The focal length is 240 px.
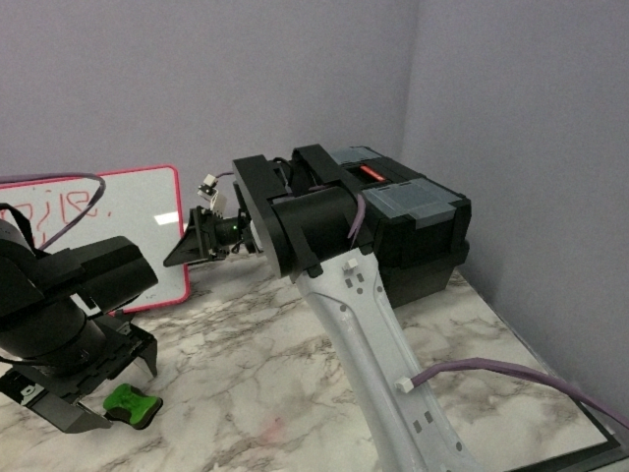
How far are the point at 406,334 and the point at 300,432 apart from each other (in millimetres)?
225

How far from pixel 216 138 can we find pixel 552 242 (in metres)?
0.79

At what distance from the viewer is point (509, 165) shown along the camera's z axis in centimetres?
41.2

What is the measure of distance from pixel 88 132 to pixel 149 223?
36.1cm

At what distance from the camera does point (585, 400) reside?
5.29 inches

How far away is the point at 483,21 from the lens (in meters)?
0.42

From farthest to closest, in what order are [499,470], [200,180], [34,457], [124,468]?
[200,180] > [34,457] > [124,468] > [499,470]

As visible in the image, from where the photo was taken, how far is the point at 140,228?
52.6 centimetres

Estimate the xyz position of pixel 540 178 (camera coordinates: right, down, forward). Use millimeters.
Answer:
(365, -92, 362)

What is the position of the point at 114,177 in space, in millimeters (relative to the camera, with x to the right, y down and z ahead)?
(-415, -122, 545)

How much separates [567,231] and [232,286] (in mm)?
619

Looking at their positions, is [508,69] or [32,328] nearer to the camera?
[32,328]

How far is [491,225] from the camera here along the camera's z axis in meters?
0.47

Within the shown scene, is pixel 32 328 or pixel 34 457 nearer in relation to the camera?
pixel 32 328

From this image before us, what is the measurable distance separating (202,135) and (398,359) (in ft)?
2.43

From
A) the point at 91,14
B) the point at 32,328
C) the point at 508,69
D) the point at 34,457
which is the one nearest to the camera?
the point at 32,328

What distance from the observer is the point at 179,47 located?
593mm

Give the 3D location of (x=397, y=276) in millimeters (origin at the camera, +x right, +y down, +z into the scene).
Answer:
(139, 67, 386)

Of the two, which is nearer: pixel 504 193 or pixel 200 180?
pixel 504 193

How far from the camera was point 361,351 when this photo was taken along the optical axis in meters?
0.17

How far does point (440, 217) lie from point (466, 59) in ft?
1.21

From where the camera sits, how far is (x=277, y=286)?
0.55 meters

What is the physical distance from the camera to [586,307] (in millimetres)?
324
